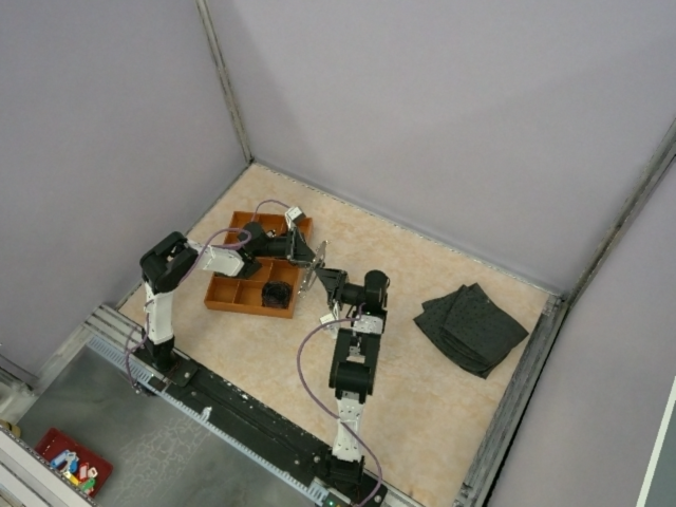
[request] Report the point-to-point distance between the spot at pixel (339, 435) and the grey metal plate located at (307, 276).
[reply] 0.40 m
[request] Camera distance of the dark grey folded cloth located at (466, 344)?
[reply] 1.40 m
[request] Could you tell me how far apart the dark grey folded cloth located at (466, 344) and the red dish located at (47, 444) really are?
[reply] 1.15 m
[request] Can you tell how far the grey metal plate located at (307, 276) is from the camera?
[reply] 1.33 m
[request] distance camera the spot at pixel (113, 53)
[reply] 1.30 m
